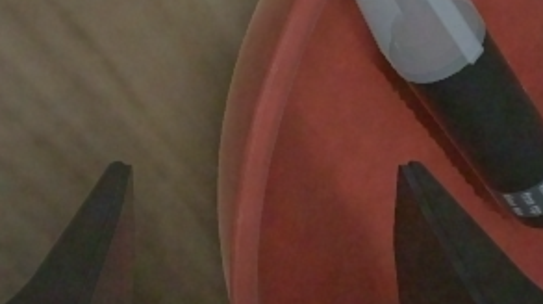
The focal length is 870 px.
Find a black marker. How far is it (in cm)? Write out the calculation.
Position in the image: (495, 102)
Endpoints: (467, 161), (540, 114)
Size in the image = √((540 - 467)² + (161 - 114)²) = 87 px
Physical size ≈ 1.9 cm
Distance from the camera = focal length · physical size / size in the image = 870 · 1.9 / 87 = 19.0 cm
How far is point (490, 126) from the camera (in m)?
0.179
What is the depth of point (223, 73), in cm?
17.7
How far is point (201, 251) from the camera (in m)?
0.186
